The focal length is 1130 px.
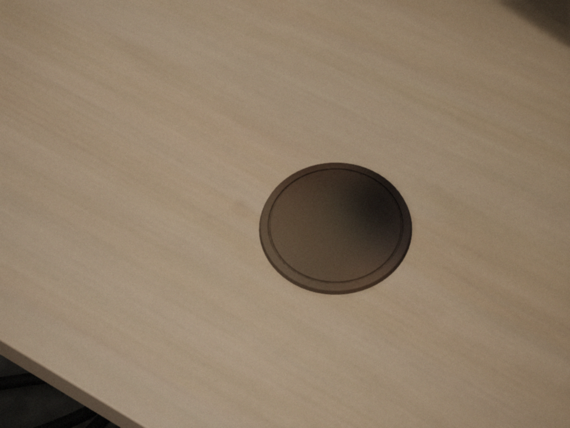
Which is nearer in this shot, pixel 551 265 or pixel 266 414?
pixel 266 414

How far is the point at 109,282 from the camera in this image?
0.353 m

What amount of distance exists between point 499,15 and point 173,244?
145 mm

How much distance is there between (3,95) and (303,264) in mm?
126

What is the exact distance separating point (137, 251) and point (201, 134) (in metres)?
0.049

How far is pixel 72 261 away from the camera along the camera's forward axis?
0.357 meters

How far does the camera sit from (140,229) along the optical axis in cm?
36.3

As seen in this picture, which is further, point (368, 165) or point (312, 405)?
point (368, 165)

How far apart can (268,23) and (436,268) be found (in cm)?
11.5

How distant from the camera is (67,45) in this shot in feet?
1.329

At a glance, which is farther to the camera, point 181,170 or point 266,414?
point 181,170

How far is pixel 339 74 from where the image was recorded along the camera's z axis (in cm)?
39.3

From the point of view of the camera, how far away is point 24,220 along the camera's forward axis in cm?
36.6

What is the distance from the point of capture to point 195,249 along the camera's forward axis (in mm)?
358

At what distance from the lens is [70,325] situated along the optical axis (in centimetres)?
34.5

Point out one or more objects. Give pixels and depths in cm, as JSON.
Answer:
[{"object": "cable grommet", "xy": [330, 208], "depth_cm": 36.1}]

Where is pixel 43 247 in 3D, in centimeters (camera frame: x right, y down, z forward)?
(-7.7, 1.1, 36.1)

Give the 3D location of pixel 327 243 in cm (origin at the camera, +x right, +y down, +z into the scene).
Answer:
(1.3, 0.9, 35.4)
